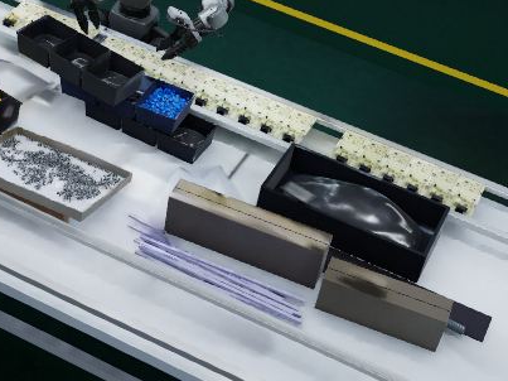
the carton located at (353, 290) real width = 0.4 feet
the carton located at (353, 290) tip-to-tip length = 0.9 feet
